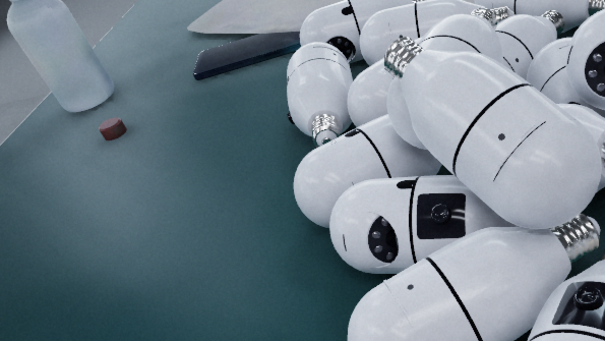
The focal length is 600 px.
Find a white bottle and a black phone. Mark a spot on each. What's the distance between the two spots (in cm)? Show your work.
White bottle: pixel (66, 79), depth ≈ 75.4 cm
Black phone: pixel (288, 44), depth ≈ 75.6 cm
Difference in the image plane ≈ 28.3 cm
Depth difference = 75.6 - 75.4 = 0.2 cm
Distance = sqrt(difference in the image plane^2 + depth difference^2) = sqrt(28.3^2 + 0.2^2) = 28.3 cm
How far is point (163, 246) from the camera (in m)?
0.519
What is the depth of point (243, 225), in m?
0.512
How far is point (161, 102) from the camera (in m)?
0.747
